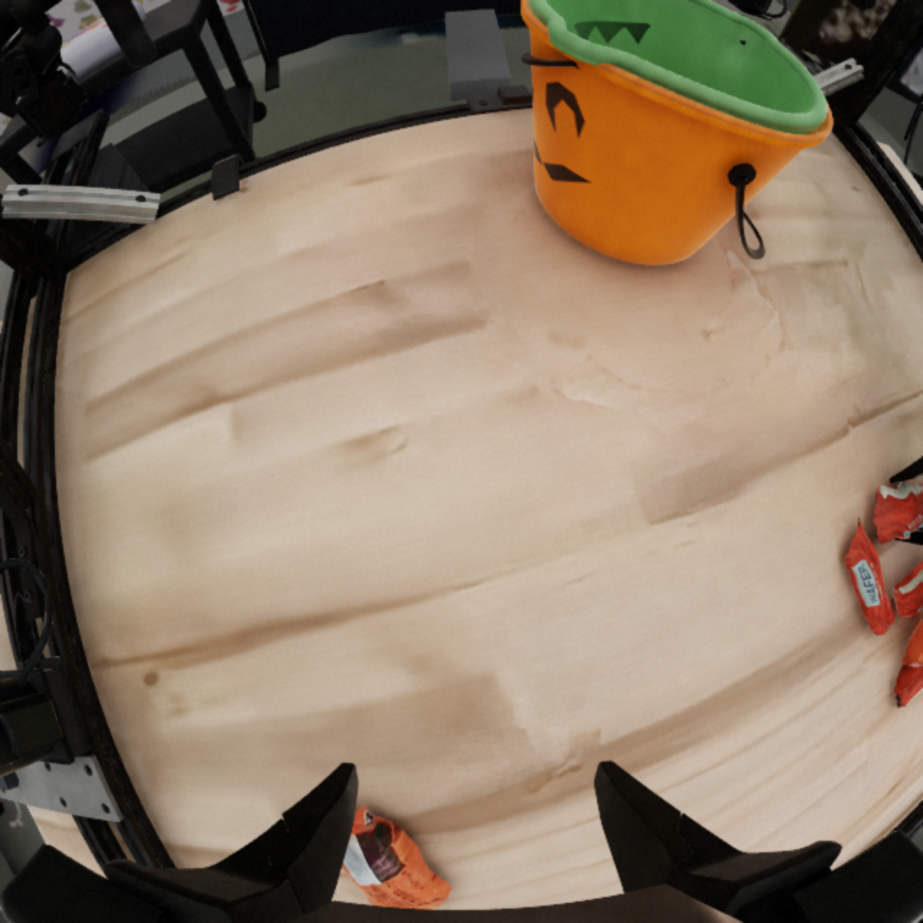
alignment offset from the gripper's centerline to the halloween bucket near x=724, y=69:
Right 16.5 cm, up 34.1 cm
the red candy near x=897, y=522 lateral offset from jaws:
Right 29.8 cm
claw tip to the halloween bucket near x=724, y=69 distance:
39.0 cm
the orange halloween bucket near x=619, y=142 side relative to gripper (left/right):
Right
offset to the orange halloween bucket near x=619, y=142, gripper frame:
Right 6.9 cm, up 23.8 cm, forward 7.1 cm
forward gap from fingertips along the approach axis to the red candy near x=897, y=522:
9.5 cm
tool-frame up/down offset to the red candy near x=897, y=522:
Up 4.5 cm
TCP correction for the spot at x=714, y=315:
Right 16.3 cm, up 17.8 cm
